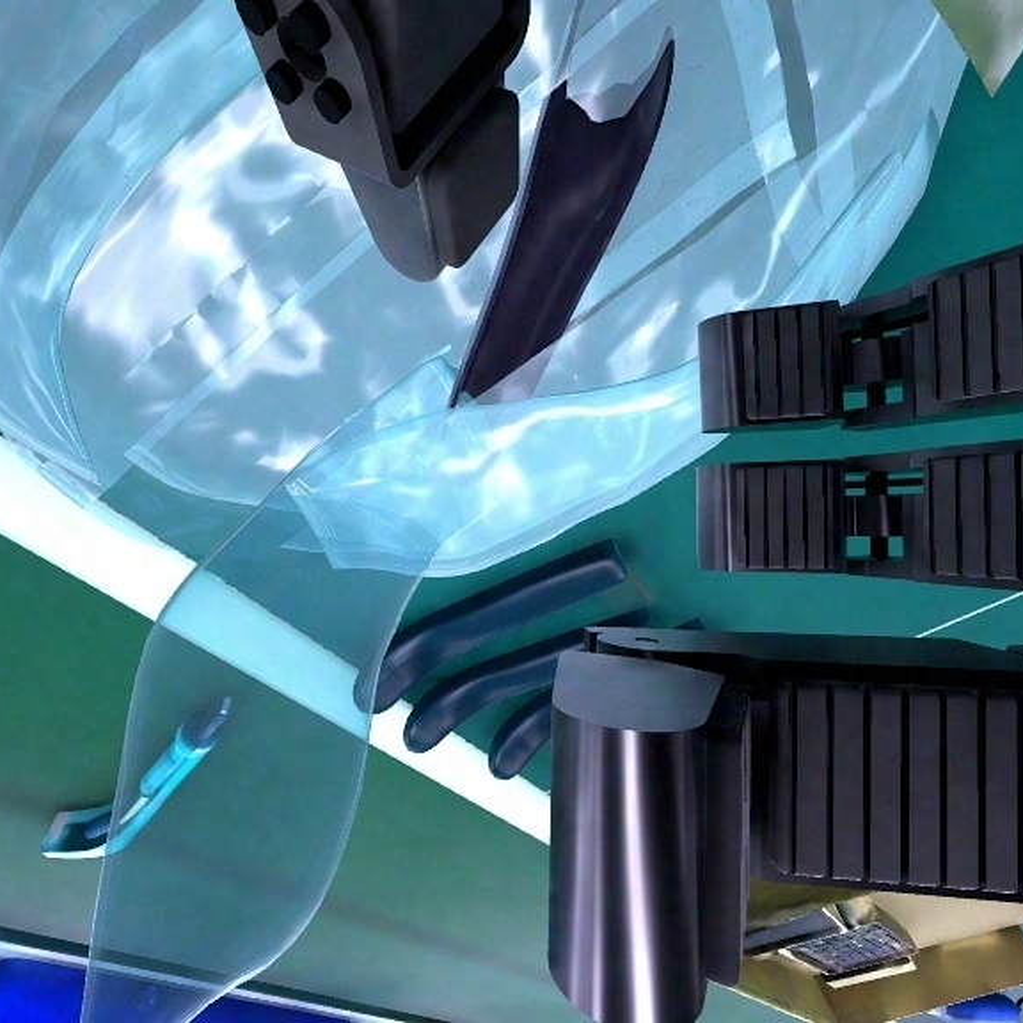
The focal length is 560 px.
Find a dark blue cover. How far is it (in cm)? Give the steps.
Position in the image: (487, 681)
Edge pixels: (403, 733), (624, 612)
Apparent size = √((624 - 403)² + (733 - 612)²) = 252 px
Real size ≈ 11.7 cm
Depth = focal length × real size / apparent size = 560 × 11.7 / 252 = 26.0 cm
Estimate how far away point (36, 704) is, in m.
0.28
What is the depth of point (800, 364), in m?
0.11
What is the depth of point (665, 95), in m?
0.12
